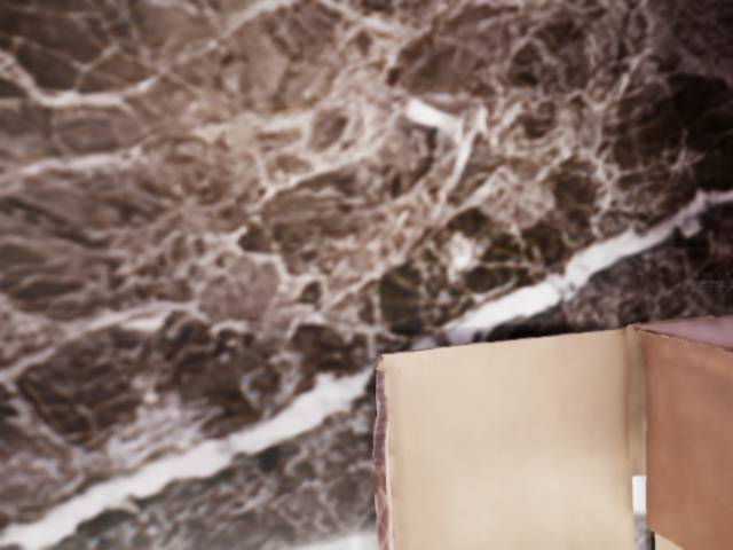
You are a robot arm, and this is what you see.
Q1. Is the spot at pixel [597, 211] or the spot at pixel [30, 21] the nearer one?
A1. the spot at pixel [30, 21]

Q2. Depth estimate for the spot at pixel [284, 218], please.
A2. approximately 12.3 centimeters

Q3. Please tell me the depth of the spot at pixel [324, 303] as seen from the camera.
A3. approximately 12.6 centimeters

Q4. What distance is the spot at pixel [47, 345] from the camera at?
A4. approximately 11.6 centimeters

Q5. What depth does the camera see the spot at pixel [87, 188] at?
A5. approximately 11.7 centimeters

Q6. what's the real distance the spot at pixel [30, 21] to the spot at pixel [284, 218]
A6. approximately 5.2 centimeters

Q7. Could you estimate how far the spot at pixel [354, 509] is from the camera?
A7. approximately 12.9 centimeters

